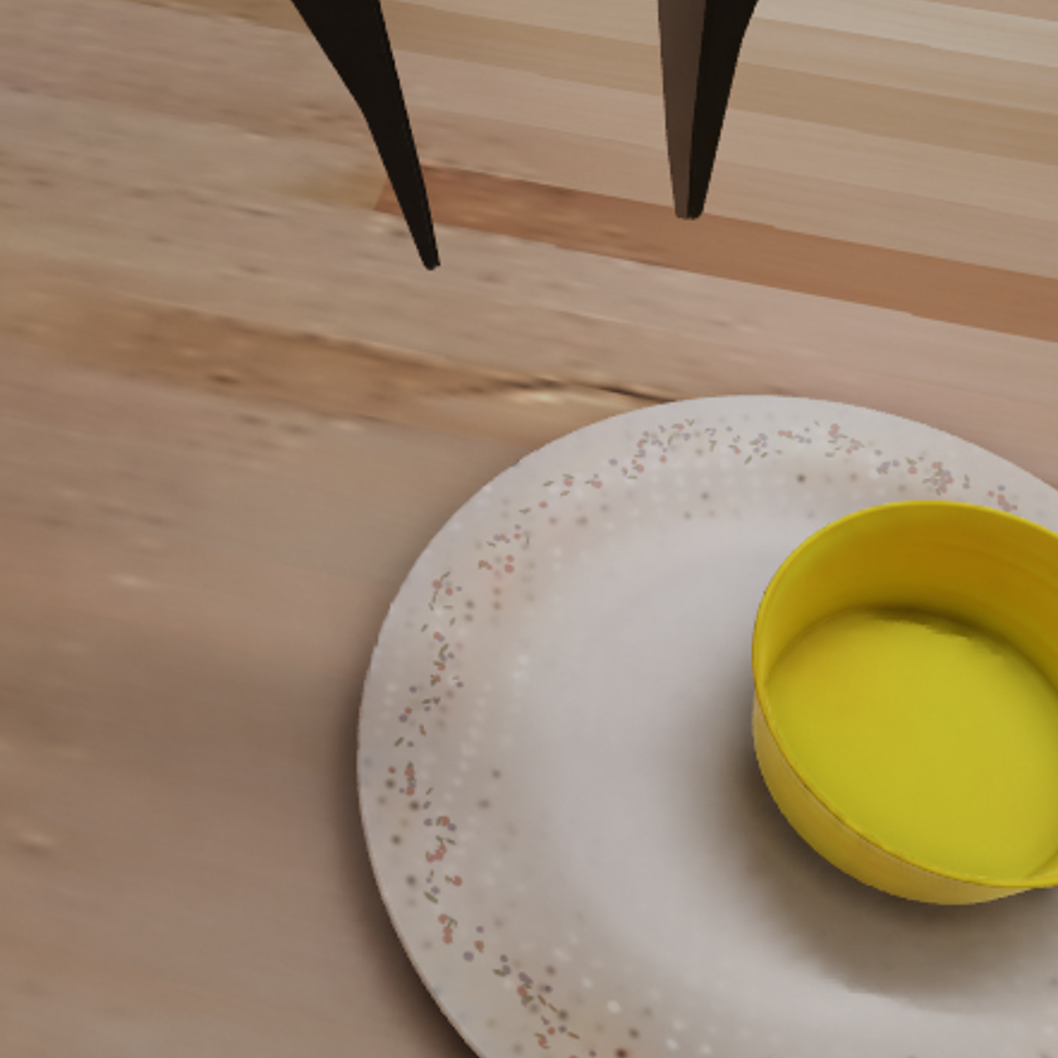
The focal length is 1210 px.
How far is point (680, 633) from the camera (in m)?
0.376
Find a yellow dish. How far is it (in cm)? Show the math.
Location: (1018, 654)
Edge pixels: (973, 505), (973, 902)
Size in the image = 902 - 505 = 397 px
True size ≈ 11.3 cm
Depth = focal length · true size / size in the image = 1210 · 11.3 / 397 = 34.4 cm
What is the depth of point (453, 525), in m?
0.379
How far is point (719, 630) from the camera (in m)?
0.377
